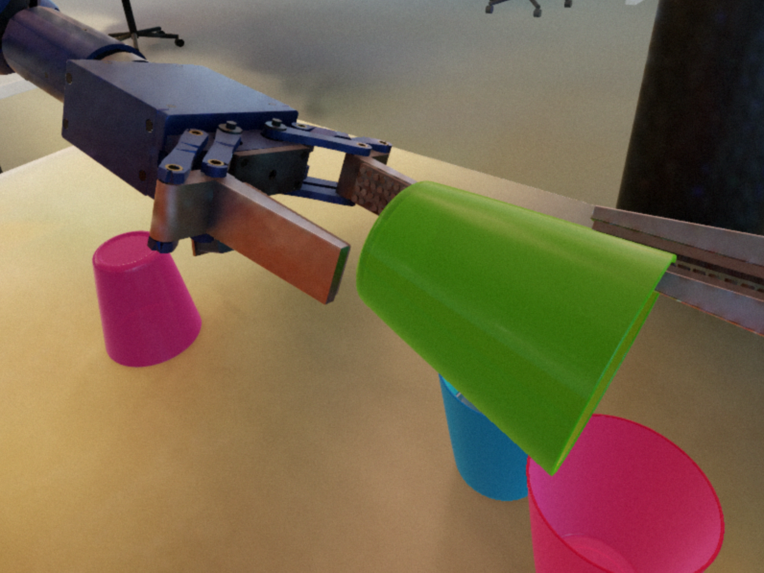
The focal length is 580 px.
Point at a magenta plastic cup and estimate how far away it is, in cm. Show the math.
Position in the image: (147, 297)
Edge pixels: (136, 230), (158, 363)
Size in pixels = sqrt((158 - 136)^2 + (363 - 230)^2) = 135 px
Real size ≈ 10.4 cm
Depth = focal length * real size / size in pixels = 580 * 10.4 / 135 = 44.7 cm
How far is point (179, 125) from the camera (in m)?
0.243
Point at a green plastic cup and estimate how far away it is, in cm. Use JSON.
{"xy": [546, 298], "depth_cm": 16.0}
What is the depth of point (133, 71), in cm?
28.8
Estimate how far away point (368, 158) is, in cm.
28.2
